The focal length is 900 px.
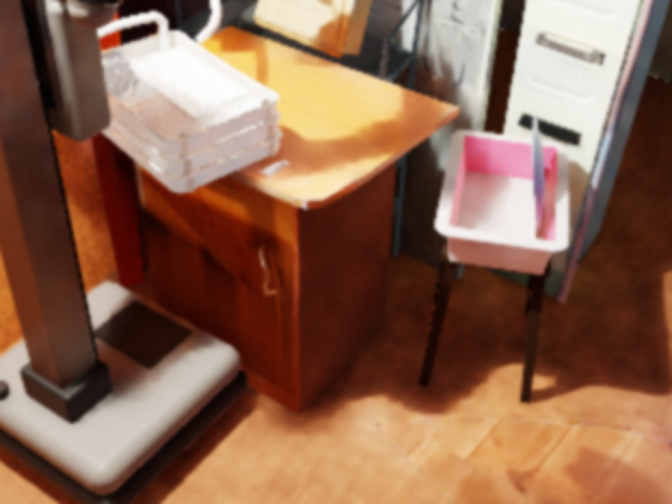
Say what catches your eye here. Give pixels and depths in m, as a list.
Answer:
- dark shoe rack (372, 52): 2.322 m
- white tray (130, 113): 1.797 m
- small furniture (532, 319): 2.193 m

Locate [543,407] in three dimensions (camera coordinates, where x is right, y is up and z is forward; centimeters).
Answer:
(54.3, -40.6, 235.0)

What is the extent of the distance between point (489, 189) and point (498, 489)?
2.440ft

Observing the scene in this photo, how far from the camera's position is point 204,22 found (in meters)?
2.483

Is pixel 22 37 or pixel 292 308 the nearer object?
pixel 22 37

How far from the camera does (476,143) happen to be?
2320 mm

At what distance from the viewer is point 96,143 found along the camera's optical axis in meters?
2.335

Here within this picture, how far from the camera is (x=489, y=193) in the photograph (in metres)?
2.291

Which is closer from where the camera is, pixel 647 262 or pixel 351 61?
pixel 351 61

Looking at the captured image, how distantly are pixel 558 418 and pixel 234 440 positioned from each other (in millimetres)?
830

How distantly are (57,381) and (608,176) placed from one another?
163.8 centimetres

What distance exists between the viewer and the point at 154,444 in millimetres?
2036

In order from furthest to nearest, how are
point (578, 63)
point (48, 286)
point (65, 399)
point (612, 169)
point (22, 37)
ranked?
point (612, 169), point (578, 63), point (65, 399), point (48, 286), point (22, 37)

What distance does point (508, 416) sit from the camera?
2326 millimetres

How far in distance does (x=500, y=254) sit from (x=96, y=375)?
37.34 inches

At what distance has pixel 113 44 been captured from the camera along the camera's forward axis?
7.138 feet

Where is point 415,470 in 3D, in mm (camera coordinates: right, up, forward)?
(195, -527, 2196)

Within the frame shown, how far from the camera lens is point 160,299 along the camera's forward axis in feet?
7.948
